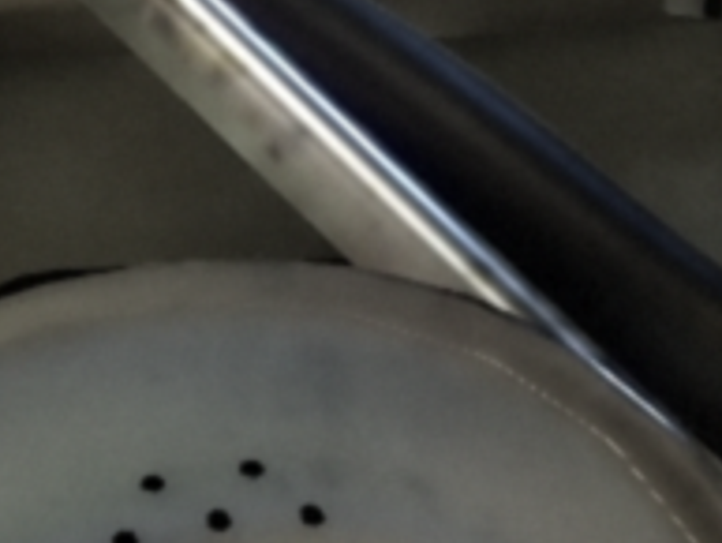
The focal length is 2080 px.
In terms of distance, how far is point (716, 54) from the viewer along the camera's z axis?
10.98 inches

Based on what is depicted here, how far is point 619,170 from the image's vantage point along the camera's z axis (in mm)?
265

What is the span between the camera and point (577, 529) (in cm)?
16.1

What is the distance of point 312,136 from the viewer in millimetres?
209

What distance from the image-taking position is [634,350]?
20.7cm
